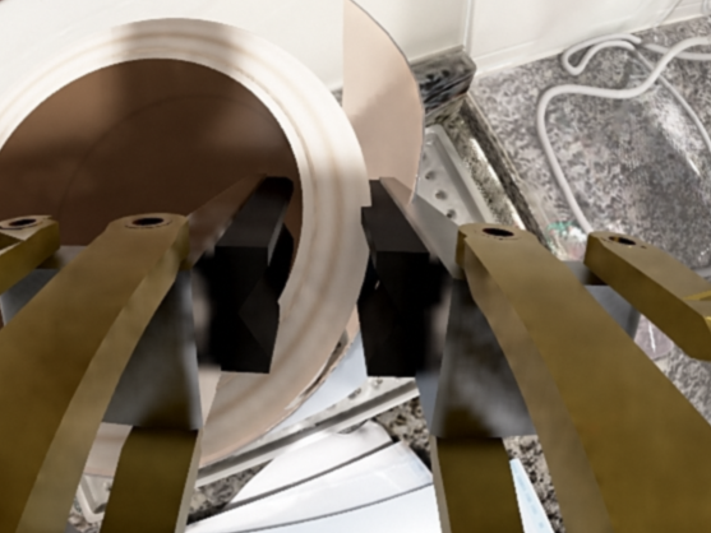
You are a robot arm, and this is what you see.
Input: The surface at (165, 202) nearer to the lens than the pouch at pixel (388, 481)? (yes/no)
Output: Yes.
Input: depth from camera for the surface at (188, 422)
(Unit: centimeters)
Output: 6.0 cm.
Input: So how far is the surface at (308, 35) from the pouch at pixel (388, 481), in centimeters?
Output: 28.1 cm.
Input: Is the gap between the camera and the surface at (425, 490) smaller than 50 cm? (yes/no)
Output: Yes.
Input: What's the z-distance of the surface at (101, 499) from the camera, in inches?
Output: 12.0 in.
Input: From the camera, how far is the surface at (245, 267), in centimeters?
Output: 6.8 cm.
